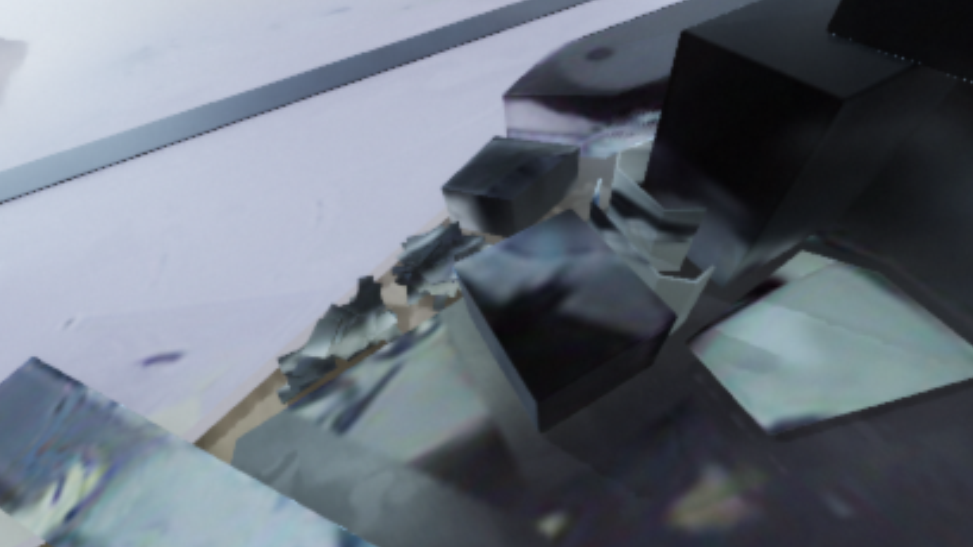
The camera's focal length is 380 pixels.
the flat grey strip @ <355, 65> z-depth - 207mm
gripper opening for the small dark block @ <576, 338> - 36mm
